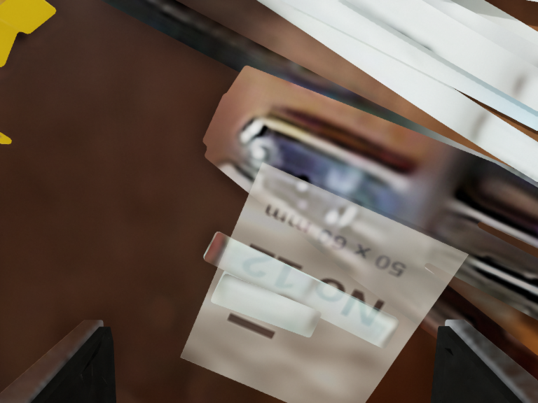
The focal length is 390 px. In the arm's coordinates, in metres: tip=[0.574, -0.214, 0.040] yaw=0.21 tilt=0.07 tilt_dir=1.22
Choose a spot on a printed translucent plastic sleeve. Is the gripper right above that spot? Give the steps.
Printed translucent plastic sleeve: at (302, 249)
Where the gripper would land: (271, 340)
Error right in the picture ≈ 0.007 m
Error up in the picture ≈ 0.025 m
Picture right, in the arm's axes = (cos(yaw), sin(yaw)) = (cos(0.21), sin(0.21)) = (0.978, 0.208)
Picture up, in the arm's axes = (-sin(yaw), cos(yaw)) = (-0.208, 0.978)
Move = error right × picture right + error up × picture up = 0.007 × (0.978, 0.208) + 0.025 × (-0.208, 0.978) = (0.002, 0.026) m
Goal = tip + move = (0.574, -0.214) + (0.002, 0.026) = (0.576, -0.188) m
Length of the move = √(0.002² + 0.026²) = 0.026 m
Lined up (within 0.02 m)? 0.026 ≥ 0.02, so no
